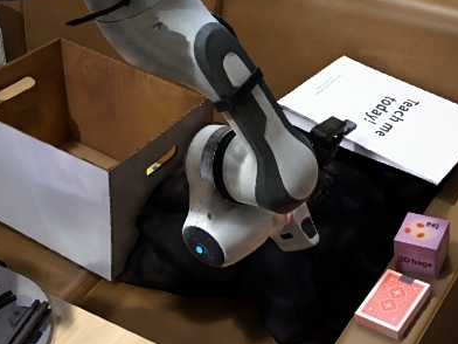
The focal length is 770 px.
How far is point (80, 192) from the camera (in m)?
1.396
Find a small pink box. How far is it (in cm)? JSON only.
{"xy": [421, 248], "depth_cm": 107.8}
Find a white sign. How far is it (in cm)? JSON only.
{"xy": [383, 121], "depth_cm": 128.5}
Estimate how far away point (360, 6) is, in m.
1.428
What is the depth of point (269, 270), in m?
1.286
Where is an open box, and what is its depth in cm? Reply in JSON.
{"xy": [119, 128], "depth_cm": 172.4}
